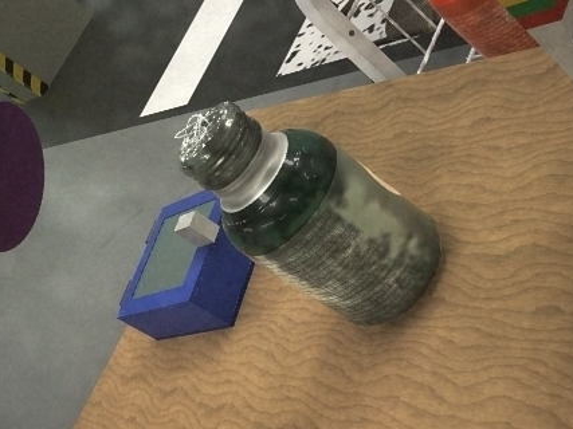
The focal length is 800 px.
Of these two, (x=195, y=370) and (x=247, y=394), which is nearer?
(x=247, y=394)

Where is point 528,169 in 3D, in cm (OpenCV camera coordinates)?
(11.5, -2.1, 38.2)

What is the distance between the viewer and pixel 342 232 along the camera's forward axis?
0.353m

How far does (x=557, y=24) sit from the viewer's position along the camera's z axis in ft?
0.943

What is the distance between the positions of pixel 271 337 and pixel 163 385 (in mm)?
109

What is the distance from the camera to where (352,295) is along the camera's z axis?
1.227 feet

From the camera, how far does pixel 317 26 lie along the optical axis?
1.805 feet

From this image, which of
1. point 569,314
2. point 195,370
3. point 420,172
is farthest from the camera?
point 195,370

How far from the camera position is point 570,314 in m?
0.320

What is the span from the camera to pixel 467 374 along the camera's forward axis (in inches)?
13.49

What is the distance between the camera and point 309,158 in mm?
348

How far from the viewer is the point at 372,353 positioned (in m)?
0.396

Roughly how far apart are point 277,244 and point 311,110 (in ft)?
0.836

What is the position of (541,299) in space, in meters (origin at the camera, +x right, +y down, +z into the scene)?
(0.106, 0.035, 0.335)

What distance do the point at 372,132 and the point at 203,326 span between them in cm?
16.7

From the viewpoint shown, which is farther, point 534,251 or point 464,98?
point 464,98

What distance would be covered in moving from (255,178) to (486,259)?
11.5 cm
